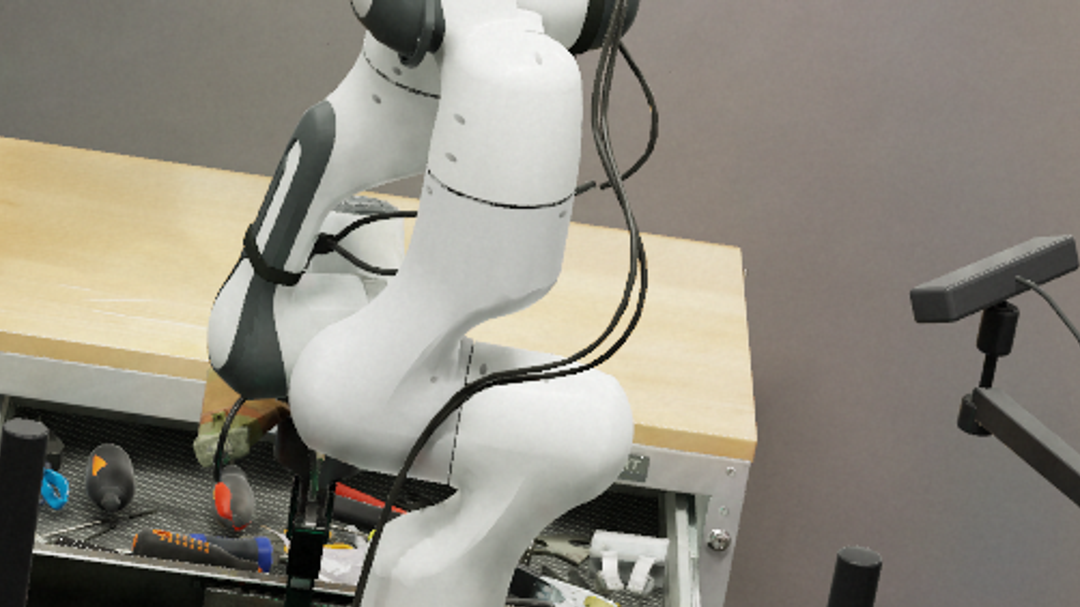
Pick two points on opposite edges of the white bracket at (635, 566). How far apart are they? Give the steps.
Physical size ≈ 6.7 cm
Endpoints: (589, 560), (666, 570)
Apparent size = √((666 − 589)² + (570 − 560)²) = 78 px
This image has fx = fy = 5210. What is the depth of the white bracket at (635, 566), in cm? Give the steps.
Depth = focal length × physical size ÷ apparent size = 5210 × 6.7 ÷ 78 = 447.5 cm
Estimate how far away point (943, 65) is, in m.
5.091
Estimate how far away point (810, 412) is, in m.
5.233
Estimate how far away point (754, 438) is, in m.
4.541
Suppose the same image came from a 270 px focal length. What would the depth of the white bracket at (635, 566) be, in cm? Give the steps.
Depth = focal length × physical size ÷ apparent size = 270 × 6.7 ÷ 78 = 23.2 cm
